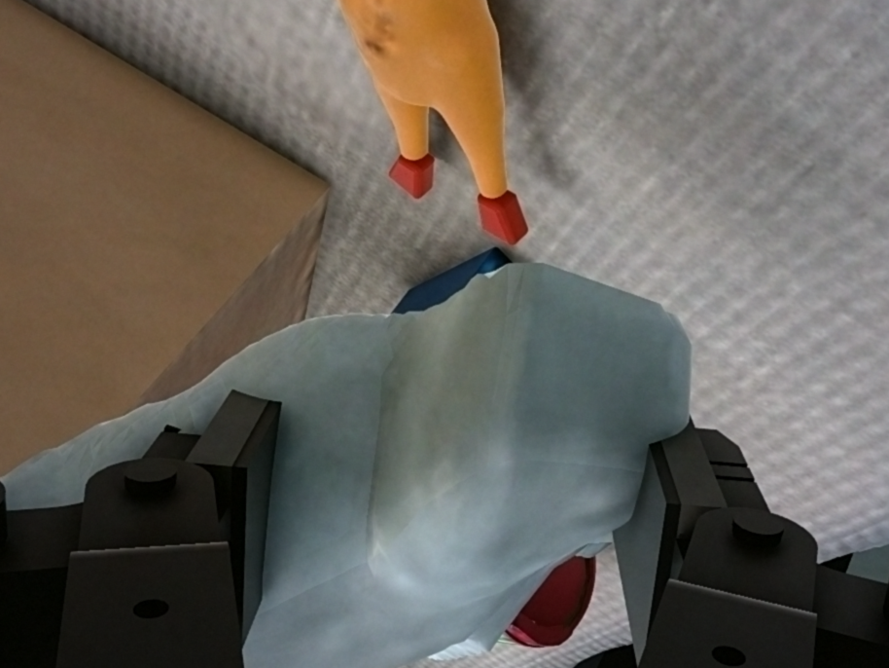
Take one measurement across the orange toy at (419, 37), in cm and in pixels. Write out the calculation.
Real size ≈ 3.7 cm
Edges: (360, 53), (491, 18)
Apparent size = √((491 - 360)² + (53 - 18)²) = 136 px
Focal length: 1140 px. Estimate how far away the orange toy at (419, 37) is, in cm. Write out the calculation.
Distance = focal length × real size / apparent size = 1140 × 3.7 / 136 = 31.0 cm
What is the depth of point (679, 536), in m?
0.121
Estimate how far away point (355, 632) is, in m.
0.146
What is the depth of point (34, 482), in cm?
13.5
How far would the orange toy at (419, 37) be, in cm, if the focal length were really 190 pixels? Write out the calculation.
Distance = focal length × real size / apparent size = 190 × 3.7 / 136 = 5.2 cm
